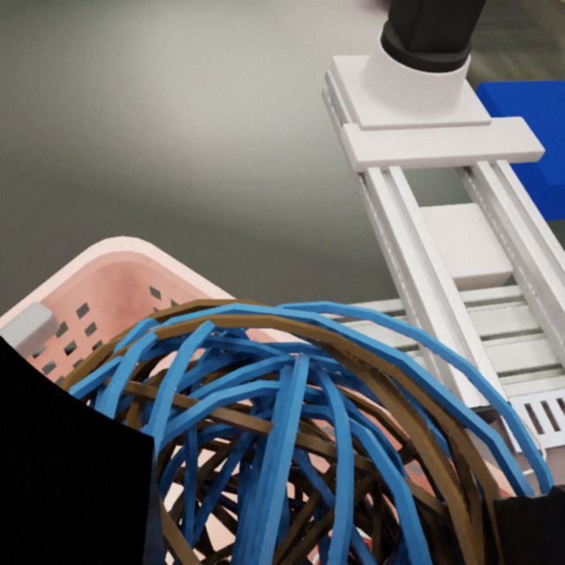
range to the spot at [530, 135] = 46 cm.
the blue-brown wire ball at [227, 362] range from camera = 9 cm.
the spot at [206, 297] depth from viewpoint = 28 cm.
